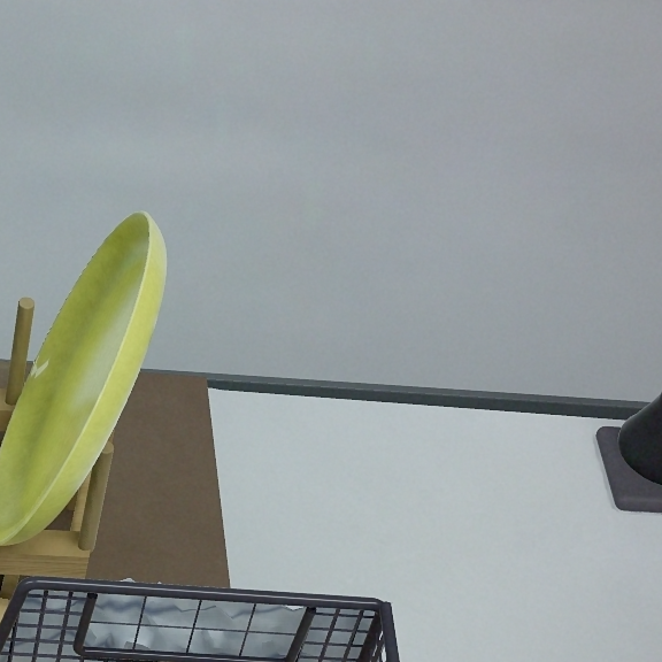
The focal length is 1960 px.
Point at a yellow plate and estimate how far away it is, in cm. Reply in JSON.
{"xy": [120, 310], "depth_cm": 101.3}
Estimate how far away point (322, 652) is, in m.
0.836
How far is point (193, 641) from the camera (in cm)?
83.7
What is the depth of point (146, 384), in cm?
121.5
